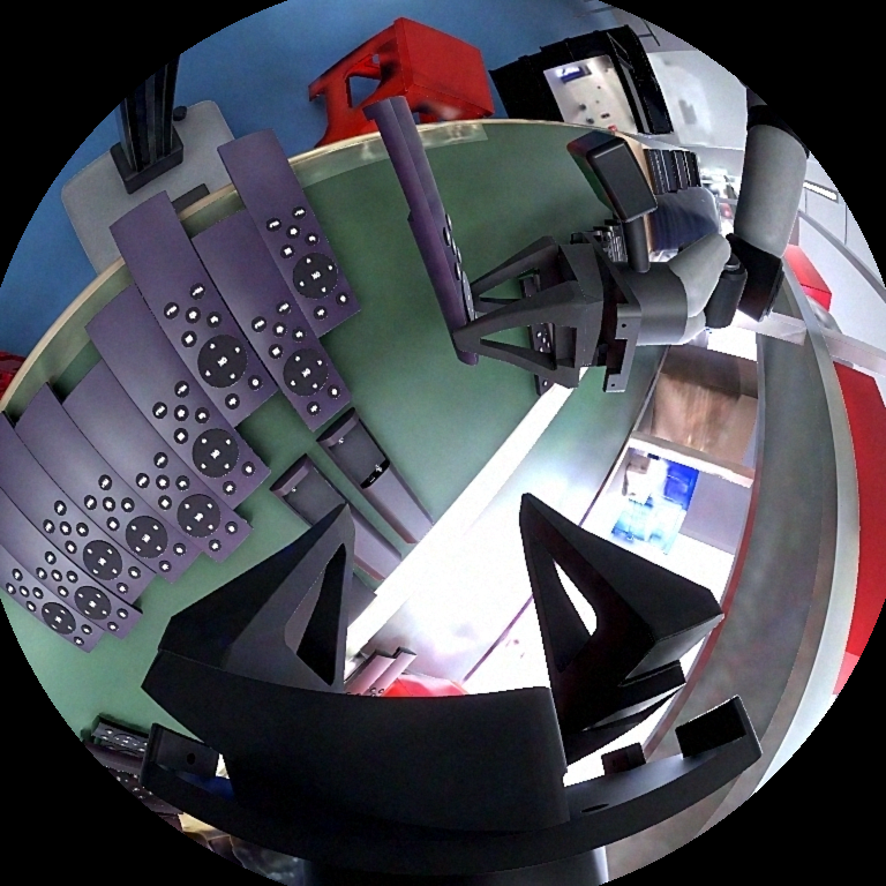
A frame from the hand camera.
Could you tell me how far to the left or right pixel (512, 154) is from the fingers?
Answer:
Right: 108 mm.
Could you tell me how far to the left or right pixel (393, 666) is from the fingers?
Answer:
Left: 61 mm.
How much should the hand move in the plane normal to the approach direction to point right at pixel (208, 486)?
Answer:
Left: 158 mm / down: 39 mm.
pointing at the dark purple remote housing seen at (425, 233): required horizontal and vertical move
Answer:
Left: 2 mm / up: 99 mm.
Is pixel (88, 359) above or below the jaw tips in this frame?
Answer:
Above.
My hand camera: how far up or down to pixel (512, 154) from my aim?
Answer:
Up: 251 mm.
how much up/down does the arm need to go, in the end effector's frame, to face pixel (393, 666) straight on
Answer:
Down: 366 mm.
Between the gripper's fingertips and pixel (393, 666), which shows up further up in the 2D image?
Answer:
The gripper's fingertips.
